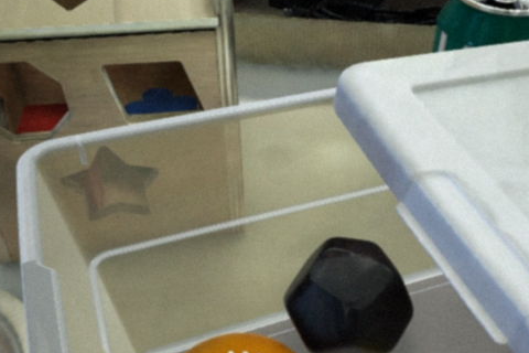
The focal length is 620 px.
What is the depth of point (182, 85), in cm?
43.5
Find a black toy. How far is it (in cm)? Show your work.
Pixel: (370, 297)
Edges: (295, 328), (400, 275)
Span in the image = √((400 − 295)² + (328 − 275)²) = 118 px
True span ≈ 5.4 cm
Distance = focal length × true span ÷ span in the image = 620 × 5.4 ÷ 118 = 28.4 cm
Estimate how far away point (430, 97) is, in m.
0.237
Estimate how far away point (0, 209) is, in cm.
32.0
